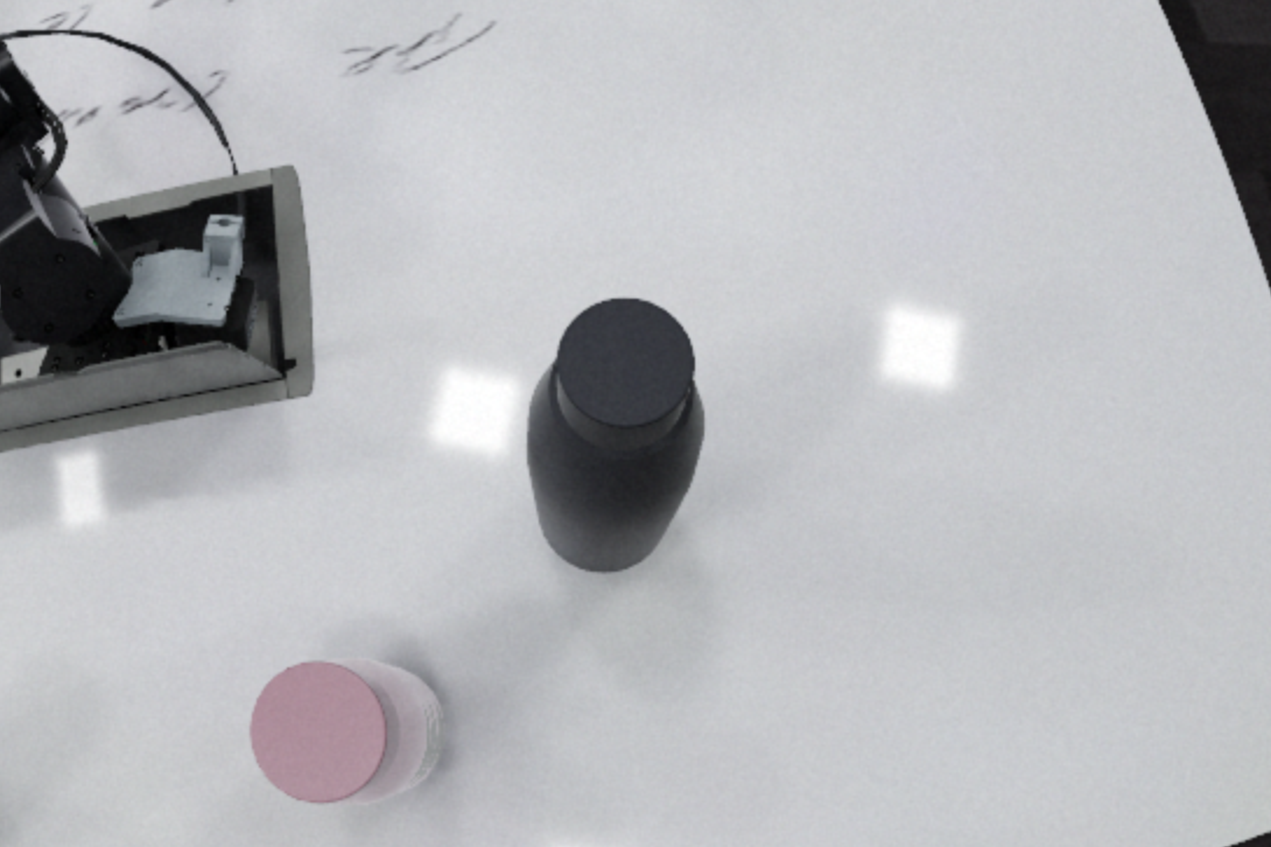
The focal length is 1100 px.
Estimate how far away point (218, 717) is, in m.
0.573
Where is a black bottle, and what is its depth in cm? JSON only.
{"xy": [626, 514], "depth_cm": 43.7}
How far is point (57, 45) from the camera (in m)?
0.646
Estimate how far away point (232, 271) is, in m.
0.575
